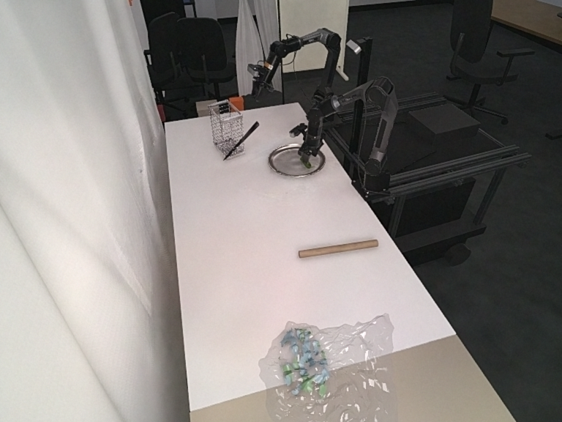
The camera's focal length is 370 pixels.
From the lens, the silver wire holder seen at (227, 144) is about 1.82m away.
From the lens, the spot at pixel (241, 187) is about 1.58m away.
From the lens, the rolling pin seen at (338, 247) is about 1.28m away.
